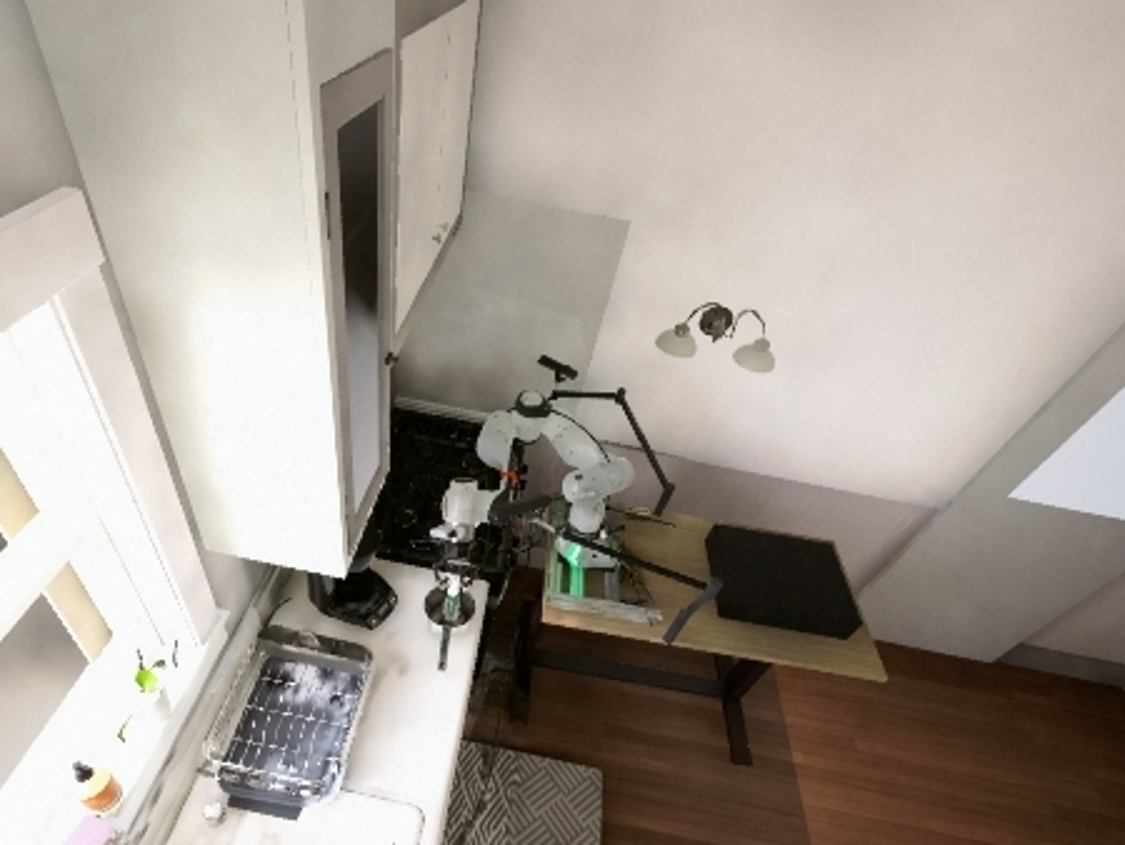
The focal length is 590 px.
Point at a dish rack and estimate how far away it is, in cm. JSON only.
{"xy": [288, 763], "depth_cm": 147.1}
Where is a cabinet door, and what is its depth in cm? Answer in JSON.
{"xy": [346, 93], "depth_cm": 78.1}
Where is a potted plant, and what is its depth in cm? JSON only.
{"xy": [146, 706], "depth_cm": 118.3}
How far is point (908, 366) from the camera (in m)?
2.11
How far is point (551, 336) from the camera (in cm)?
224.8
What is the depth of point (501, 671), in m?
2.74
